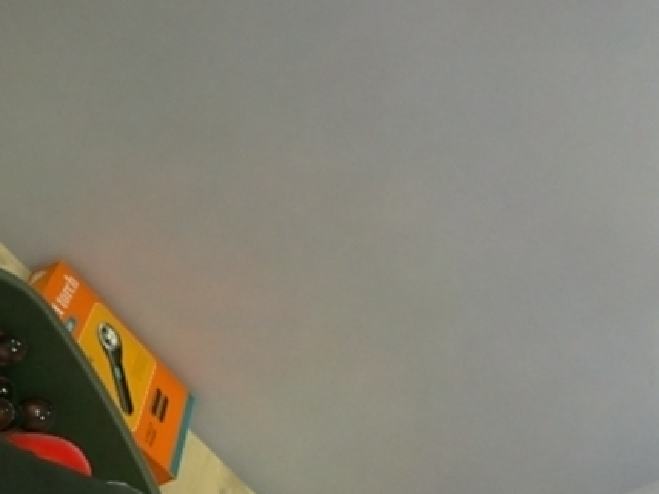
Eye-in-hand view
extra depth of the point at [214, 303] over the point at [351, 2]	5.5 inches
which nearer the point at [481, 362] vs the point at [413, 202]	the point at [413, 202]
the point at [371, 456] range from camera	30.3 inches
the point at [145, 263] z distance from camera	25.3 inches
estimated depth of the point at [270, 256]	25.1 inches
